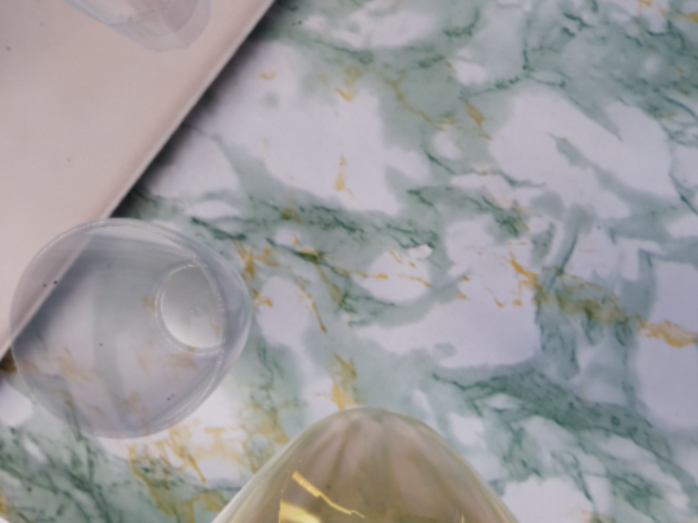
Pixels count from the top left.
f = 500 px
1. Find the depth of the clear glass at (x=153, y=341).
roughly 236 mm
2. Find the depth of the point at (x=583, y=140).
roughly 236 mm
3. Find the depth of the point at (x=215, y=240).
roughly 244 mm
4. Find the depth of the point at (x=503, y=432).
roughly 237 mm
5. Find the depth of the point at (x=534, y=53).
roughly 238 mm
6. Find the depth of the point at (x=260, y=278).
roughly 243 mm
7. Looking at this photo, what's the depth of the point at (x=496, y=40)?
roughly 239 mm
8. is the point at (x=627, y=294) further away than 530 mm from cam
no
